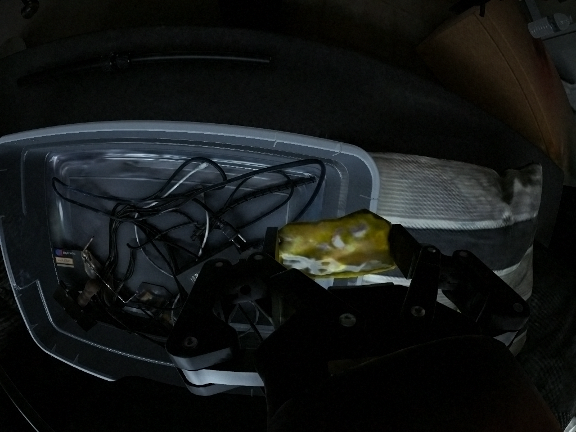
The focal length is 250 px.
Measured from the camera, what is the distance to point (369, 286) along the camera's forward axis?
3.81 inches

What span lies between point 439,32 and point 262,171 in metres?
0.911

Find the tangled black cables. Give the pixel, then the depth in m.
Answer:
[184, 282], 0.356 m

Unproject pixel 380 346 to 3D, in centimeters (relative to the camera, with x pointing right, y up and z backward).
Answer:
(2.9, -4.1, -6.6)

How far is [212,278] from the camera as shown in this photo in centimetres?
9.9

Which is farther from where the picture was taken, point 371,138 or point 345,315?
point 371,138

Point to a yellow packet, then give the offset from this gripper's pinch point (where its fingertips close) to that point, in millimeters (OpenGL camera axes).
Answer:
[337,254], offset (1, -14, 14)

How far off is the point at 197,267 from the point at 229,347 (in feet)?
1.031

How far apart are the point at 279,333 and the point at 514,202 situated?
1.336ft

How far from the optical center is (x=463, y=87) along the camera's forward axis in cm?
72.3

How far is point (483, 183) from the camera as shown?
0.270 m

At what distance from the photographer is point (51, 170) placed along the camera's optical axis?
304mm

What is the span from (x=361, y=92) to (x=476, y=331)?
0.384 m

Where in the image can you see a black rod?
[116, 58]

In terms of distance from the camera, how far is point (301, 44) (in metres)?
0.328

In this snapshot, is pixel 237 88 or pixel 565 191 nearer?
pixel 237 88

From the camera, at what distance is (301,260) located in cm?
16.1

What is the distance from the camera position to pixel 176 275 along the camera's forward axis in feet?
1.157

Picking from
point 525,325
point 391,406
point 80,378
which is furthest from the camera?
point 80,378

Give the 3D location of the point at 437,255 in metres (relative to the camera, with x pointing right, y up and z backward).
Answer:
(0.077, -0.020, -0.111)
